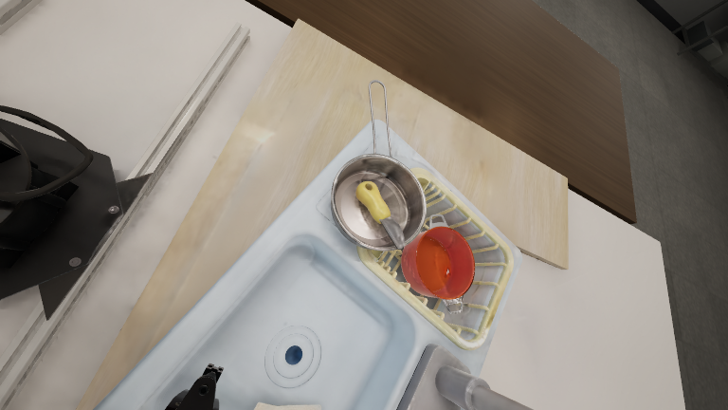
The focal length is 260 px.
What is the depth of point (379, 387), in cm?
26.4
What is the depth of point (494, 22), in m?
0.700
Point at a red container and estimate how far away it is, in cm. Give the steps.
Pixel: (447, 279)
Edges: (420, 294), (466, 240)
Span in the image = sqrt((466 - 420)^2 + (294 - 240)^2) = 71 px
Physical span: about 9.0 cm
Depth = focal length * physical span / span in the image = 260 * 9.0 / 71 = 33.0 cm
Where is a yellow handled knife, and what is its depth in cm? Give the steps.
Pixel: (375, 201)
Edges: (360, 183), (404, 240)
Span in the image = sqrt((404 - 360)^2 + (240 - 183)^2) = 72 px
Physical span: about 7.1 cm
Depth = focal length * physical span / span in the image = 260 * 7.1 / 72 = 25.6 cm
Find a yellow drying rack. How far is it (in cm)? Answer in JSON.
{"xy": [427, 313], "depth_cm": 26.8}
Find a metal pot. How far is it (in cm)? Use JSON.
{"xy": [400, 192], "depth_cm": 29.8}
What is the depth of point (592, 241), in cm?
56.9
